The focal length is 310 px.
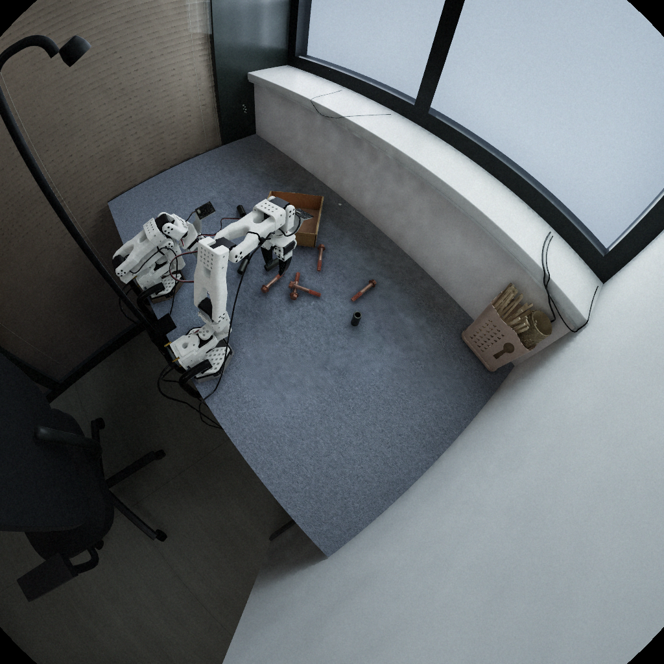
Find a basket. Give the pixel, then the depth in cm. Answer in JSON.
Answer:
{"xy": [486, 358], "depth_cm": 63.5}

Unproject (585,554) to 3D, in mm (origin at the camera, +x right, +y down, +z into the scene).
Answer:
(156, 137, 106)

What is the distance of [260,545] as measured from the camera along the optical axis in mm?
1027

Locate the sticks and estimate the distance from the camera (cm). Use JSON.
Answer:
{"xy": [500, 303], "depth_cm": 57.2}

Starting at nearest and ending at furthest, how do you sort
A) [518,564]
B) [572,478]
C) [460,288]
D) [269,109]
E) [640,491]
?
[640,491] → [518,564] → [572,478] → [460,288] → [269,109]

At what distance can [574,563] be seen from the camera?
0.352 feet

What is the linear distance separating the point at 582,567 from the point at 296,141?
1.073 m

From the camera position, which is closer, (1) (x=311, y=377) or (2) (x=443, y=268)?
(1) (x=311, y=377)

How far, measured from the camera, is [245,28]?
1.895 ft

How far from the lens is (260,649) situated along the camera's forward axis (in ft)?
0.751

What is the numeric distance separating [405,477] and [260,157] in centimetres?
101.4

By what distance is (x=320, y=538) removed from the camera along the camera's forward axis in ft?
1.527

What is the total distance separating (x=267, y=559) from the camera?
718 millimetres

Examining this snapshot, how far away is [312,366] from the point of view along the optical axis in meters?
0.608

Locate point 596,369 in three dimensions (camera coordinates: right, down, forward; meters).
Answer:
(0.332, 0.048, 0.281)

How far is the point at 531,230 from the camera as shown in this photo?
1.620 ft

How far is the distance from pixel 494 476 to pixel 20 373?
1078mm

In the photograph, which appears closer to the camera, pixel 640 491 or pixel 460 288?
pixel 640 491

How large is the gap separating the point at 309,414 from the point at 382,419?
0.143 metres
